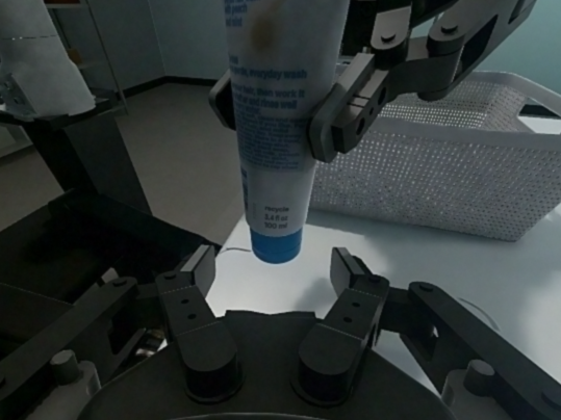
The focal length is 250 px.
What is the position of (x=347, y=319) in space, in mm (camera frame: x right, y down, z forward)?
(19, 33, 72)

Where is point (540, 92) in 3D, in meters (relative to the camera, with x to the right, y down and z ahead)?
(0.331, -0.145, 0.361)

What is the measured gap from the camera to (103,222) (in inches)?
23.56

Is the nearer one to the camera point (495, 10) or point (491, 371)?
point (491, 371)

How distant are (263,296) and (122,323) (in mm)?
152

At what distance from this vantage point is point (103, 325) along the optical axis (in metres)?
0.078

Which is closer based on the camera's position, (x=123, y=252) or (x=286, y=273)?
(x=286, y=273)

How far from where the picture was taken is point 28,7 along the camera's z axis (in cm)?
50.1

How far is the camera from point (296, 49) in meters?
0.092

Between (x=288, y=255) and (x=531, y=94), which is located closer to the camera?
(x=288, y=255)

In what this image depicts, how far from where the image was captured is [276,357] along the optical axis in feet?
0.208

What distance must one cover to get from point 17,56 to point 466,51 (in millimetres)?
758

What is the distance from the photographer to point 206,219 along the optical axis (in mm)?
1507

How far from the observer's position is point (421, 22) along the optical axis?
0.131 metres

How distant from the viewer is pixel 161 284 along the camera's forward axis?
0.318ft

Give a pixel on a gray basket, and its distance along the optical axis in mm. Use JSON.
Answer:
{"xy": [483, 171], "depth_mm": 265}

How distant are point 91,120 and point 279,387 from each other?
777mm

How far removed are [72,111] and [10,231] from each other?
474mm
